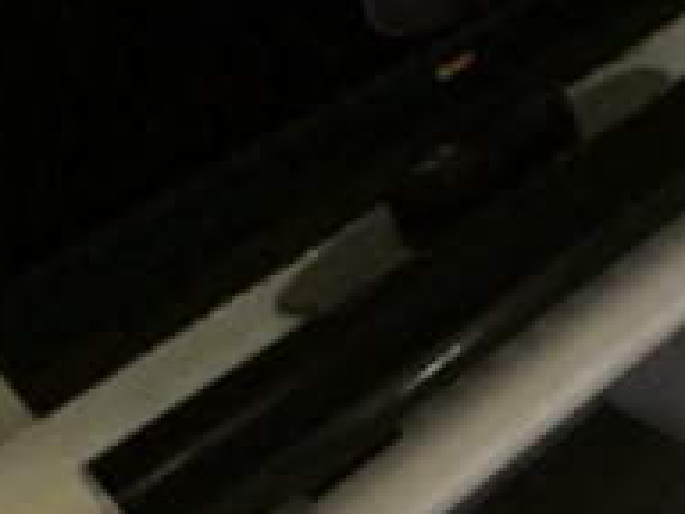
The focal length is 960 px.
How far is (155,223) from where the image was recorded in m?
0.70

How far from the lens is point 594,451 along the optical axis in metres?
0.85

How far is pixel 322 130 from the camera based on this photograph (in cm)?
73.6

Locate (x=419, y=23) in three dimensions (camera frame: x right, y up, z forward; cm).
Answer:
(1.9, 5.1, 22.1)

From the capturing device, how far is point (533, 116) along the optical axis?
2.630 feet

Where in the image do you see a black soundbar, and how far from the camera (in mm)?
(451, 301), 571 mm

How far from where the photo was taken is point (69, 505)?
2.245 ft

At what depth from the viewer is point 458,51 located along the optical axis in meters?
0.77

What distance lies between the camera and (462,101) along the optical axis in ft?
2.57

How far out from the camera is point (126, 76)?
0.68 m
